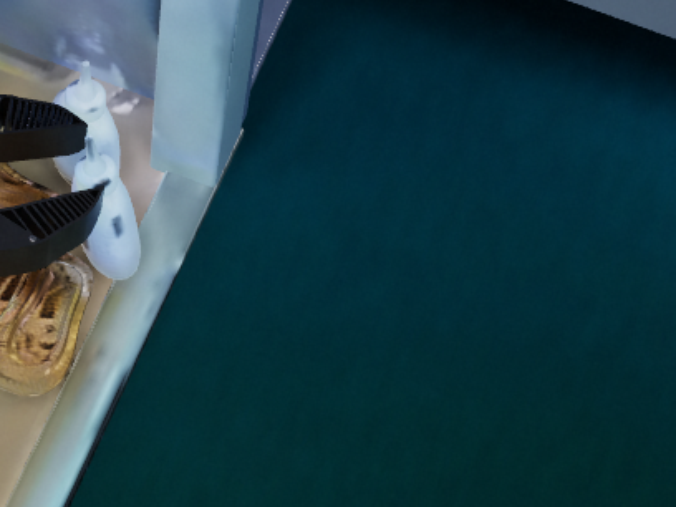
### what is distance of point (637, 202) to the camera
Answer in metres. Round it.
1.08 meters

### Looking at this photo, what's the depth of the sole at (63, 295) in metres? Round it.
0.99 meters

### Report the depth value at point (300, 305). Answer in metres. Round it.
1.02 meters

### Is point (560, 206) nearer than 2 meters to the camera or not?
yes

